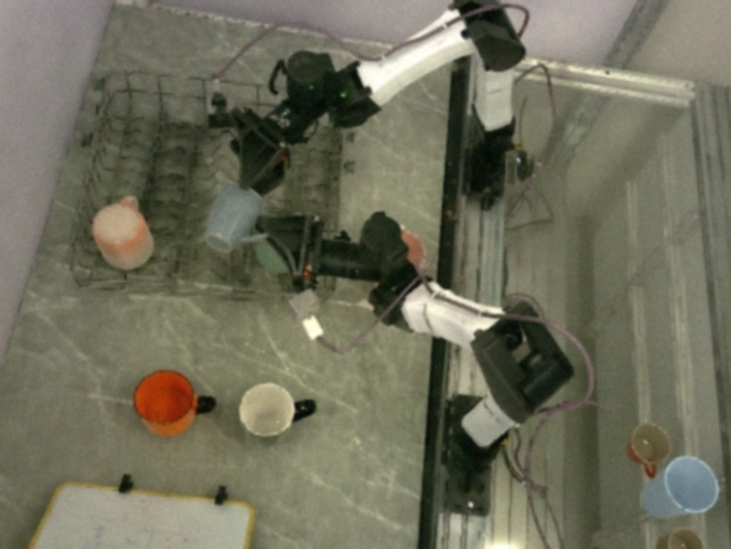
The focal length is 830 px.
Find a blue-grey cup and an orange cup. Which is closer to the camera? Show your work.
Blue-grey cup: at (227, 215), depth ≈ 121.1 cm
Orange cup: at (174, 397), depth ≈ 136.9 cm
Compare the depths: 121.1 < 136.9
Closer: blue-grey cup
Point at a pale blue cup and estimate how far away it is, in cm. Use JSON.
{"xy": [658, 499], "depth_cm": 133.6}
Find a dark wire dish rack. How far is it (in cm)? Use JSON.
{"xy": [105, 110], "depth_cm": 151.3}
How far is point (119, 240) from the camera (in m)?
1.372
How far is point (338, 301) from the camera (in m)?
1.497
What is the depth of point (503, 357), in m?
1.017
